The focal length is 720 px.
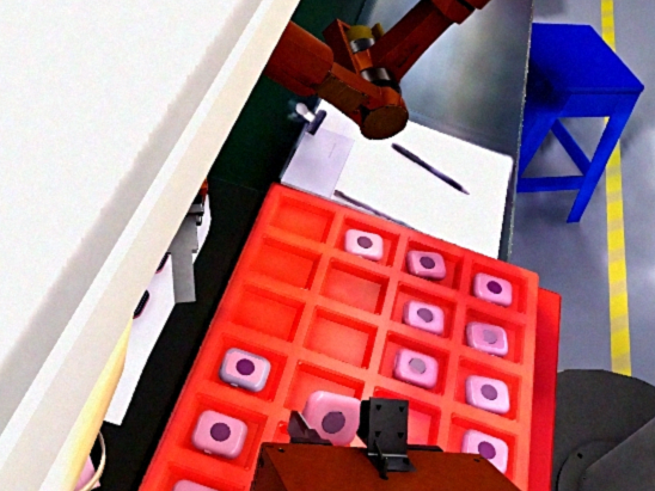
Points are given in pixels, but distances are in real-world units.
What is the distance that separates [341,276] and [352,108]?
0.187 metres

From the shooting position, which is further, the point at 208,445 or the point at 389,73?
the point at 389,73

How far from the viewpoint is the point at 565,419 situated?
50.52 inches

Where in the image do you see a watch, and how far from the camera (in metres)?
(497,338), 0.786 metres

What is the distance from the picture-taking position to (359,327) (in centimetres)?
76.0

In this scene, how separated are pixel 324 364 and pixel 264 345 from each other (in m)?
0.062

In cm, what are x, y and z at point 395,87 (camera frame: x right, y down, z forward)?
(7.9, -18.5, 84.9)

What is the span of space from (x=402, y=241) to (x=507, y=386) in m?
0.200

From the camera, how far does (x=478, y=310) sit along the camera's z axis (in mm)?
807

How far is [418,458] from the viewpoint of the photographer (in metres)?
0.456

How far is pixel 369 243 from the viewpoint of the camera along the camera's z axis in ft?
2.719

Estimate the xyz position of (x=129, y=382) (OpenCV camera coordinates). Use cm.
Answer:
(-18.8, 13.0, 68.2)

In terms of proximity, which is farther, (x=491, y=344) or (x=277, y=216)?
(x=277, y=216)

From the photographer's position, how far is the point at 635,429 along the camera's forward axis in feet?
4.261

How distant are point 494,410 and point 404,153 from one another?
42.6cm

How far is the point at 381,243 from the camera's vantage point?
836 mm

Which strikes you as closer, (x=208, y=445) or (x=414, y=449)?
(x=414, y=449)

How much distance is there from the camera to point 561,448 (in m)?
1.244
